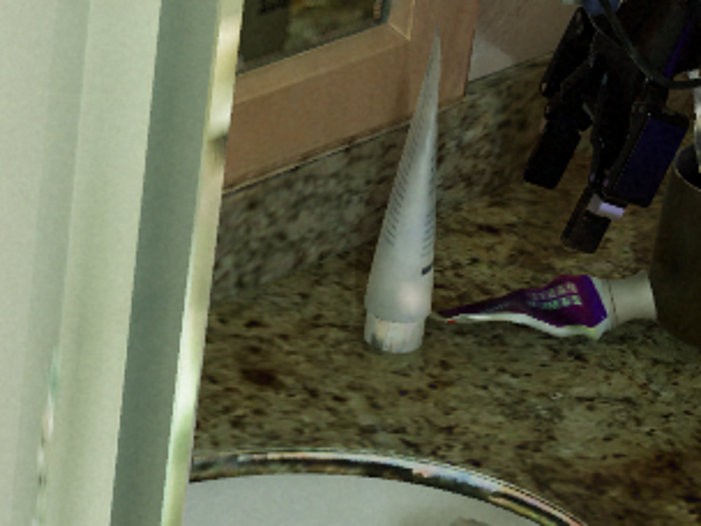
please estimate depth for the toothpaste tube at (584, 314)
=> 8.6 feet.
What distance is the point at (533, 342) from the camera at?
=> 8.6 feet.
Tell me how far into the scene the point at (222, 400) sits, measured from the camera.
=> 8.3 feet.
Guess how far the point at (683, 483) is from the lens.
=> 8.2 feet.
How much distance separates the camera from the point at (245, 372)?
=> 8.4 feet.
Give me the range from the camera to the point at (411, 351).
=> 8.5 feet.
